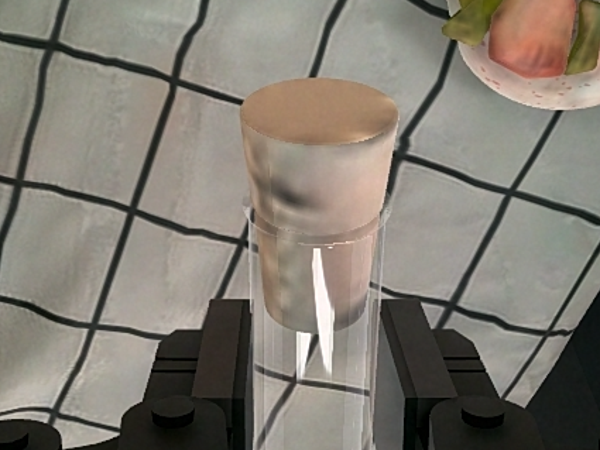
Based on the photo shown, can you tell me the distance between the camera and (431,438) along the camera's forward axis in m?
0.12

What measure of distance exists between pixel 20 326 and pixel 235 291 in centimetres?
7.6

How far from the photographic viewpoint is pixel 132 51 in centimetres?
32.2

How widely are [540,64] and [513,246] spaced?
4.09 inches

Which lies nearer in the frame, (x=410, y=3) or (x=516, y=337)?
(x=410, y=3)

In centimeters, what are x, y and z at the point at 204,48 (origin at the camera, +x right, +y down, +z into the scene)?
(-2.9, -5.3, 32.2)

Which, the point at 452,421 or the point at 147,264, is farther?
the point at 147,264

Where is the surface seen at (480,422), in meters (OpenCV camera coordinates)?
(0.020, 0.022, 0.122)

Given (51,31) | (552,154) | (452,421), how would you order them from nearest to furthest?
(452,421), (51,31), (552,154)

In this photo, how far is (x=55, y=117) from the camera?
12.99 inches

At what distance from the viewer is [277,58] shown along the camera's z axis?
1.063 feet

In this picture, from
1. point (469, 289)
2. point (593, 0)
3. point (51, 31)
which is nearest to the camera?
point (593, 0)

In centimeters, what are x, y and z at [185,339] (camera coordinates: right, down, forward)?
(-1.7, 1.7, 15.8)

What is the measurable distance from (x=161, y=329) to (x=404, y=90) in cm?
12.1

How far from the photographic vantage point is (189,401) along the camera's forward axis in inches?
4.92

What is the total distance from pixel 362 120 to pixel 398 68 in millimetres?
192

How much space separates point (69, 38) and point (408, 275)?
137mm

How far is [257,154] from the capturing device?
0.14 meters

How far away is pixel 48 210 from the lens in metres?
0.35

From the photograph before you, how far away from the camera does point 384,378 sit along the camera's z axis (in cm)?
15.3

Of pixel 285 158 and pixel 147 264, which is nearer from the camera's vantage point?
pixel 285 158

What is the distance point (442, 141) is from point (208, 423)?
230 mm

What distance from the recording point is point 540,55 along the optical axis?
268mm
